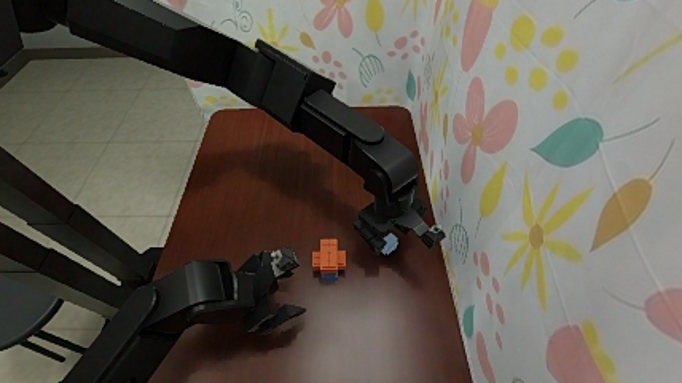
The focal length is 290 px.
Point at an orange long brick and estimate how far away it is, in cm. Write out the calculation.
Position in the image: (327, 267)
Opposite edges: (329, 239), (329, 272)
Size in the image = 272 - 239 = 33 px
Real size: about 6.3 cm
Distance from the camera = focal length * real size / size in the image = 290 * 6.3 / 33 = 55.4 cm
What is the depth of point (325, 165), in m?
0.742
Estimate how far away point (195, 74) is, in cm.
48.8
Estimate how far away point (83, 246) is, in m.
0.597
